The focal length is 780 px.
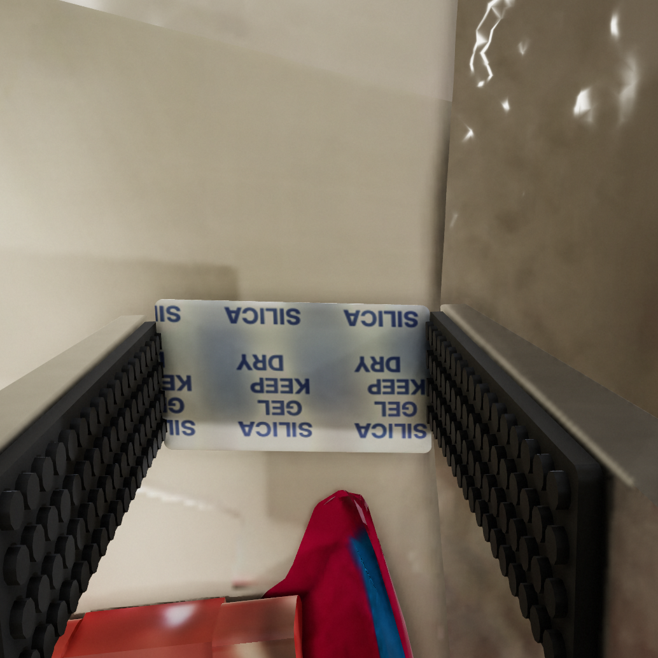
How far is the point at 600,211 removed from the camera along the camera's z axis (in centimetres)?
14.4

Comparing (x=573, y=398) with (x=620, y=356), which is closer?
(x=573, y=398)

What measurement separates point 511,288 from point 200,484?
0.08 meters

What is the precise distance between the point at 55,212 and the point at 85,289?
0.02 metres

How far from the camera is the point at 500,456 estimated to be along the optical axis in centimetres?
8.3

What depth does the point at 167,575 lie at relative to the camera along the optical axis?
174 millimetres

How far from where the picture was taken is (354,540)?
0.560ft

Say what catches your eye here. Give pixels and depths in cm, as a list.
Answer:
- silica gel packet (352,366): 13.0 cm
- crumpled magenta cloth (330,588): 16.7 cm

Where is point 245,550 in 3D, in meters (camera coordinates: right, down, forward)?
(-0.018, 0.049, 0.173)

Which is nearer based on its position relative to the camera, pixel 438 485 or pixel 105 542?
pixel 105 542

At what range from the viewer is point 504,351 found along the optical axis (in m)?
0.10

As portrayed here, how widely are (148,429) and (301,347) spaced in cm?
2.9

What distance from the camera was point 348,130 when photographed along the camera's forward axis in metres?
0.16

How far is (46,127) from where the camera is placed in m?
0.16

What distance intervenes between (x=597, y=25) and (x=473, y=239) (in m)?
0.04

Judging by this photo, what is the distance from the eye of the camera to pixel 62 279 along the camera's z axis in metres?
0.16

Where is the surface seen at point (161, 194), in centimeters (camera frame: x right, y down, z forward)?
(-3.4, -2.7, 15.8)
